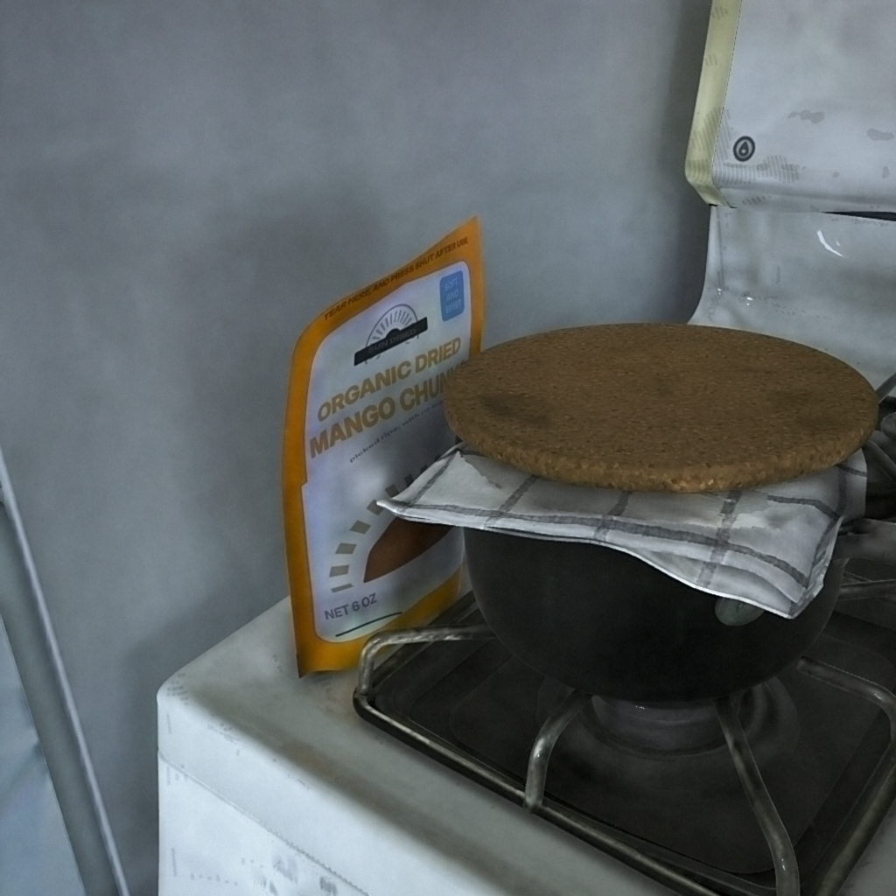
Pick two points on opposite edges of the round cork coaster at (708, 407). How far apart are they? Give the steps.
Physical size ≈ 17.2 cm
Endpoints: (443, 407), (878, 407)
Size in pixels = 878 - 443 = 435 px
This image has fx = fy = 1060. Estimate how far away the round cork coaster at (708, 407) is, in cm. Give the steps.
Depth = focal length × physical size / size in pixels = 1060 × 17.2 / 435 = 41.9 cm
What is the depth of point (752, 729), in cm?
47.6
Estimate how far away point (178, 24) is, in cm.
45.0
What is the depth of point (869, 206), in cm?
71.8
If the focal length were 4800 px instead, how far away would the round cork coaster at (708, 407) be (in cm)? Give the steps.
Depth = focal length × physical size / size in pixels = 4800 × 17.2 / 435 = 189.8 cm
